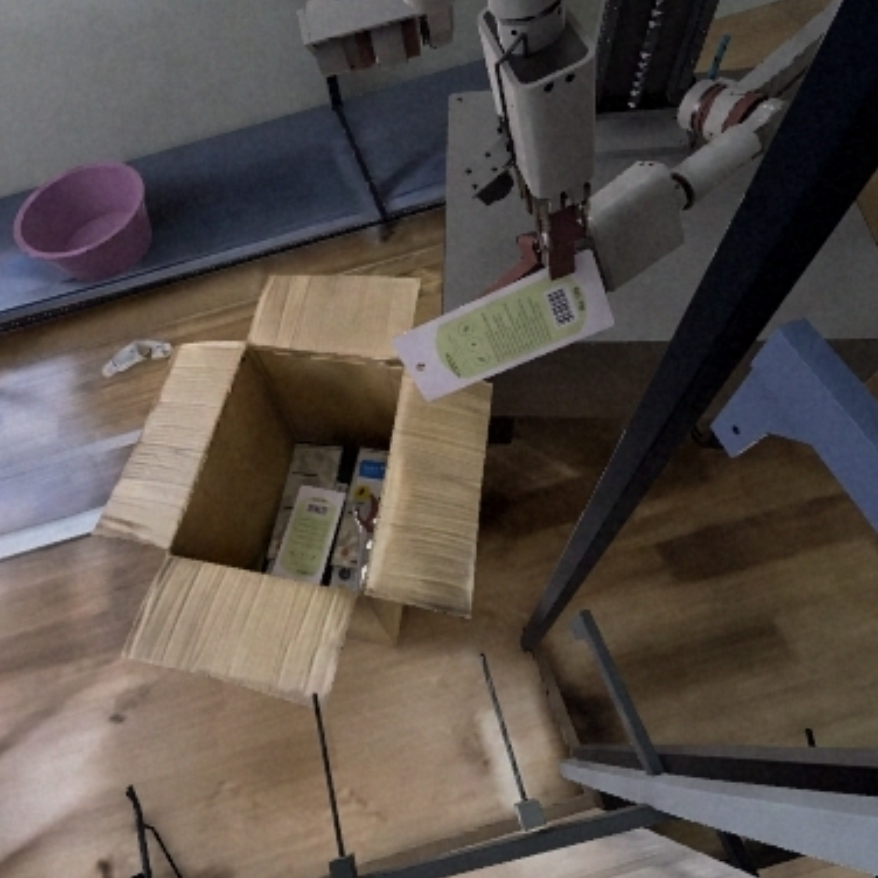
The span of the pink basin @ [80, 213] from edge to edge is 29.9 cm.
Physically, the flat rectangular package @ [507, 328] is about 18.3 cm in length.
